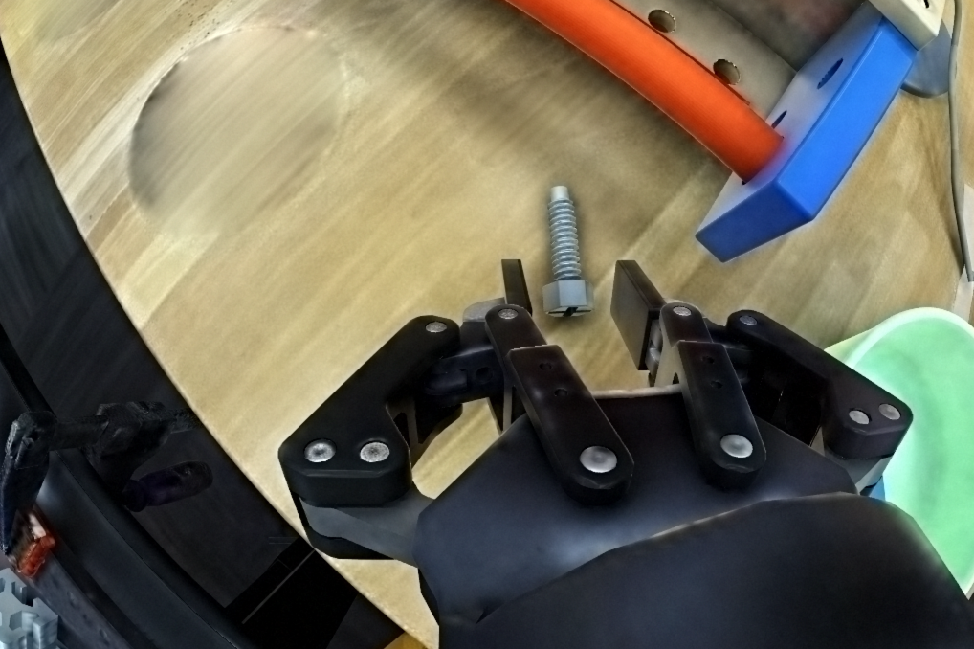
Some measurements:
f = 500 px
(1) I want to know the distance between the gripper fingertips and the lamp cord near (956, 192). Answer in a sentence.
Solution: The lamp cord near (956, 192) is 256 mm away.
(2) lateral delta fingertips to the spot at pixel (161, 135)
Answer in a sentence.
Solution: It comes to 194 mm to the left.
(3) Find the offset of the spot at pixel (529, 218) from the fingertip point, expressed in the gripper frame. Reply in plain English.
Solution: 10 mm to the left, 13 mm up and 38 mm forward to reach the spot at pixel (529, 218).
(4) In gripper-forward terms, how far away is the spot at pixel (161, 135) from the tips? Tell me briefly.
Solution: Approx. 69 mm.
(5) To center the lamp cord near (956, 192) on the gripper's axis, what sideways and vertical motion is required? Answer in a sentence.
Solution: The sideways and vertical offset from the gripper's axis to the lamp cord near (956, 192) is 250 mm to the right and 41 mm up.
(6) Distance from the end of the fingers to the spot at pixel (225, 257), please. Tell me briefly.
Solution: My estimate: 147 mm.
